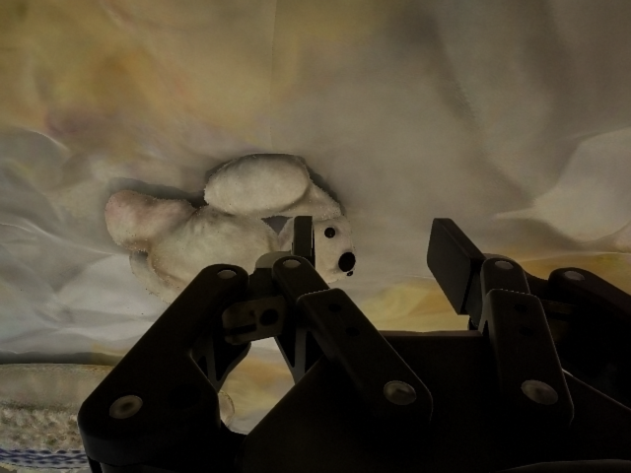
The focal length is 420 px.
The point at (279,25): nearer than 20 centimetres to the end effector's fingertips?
Yes.
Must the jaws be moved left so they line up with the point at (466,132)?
No.
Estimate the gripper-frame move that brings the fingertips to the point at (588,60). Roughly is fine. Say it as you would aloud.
Right twelve centimetres, then up six centimetres, then forward six centimetres.
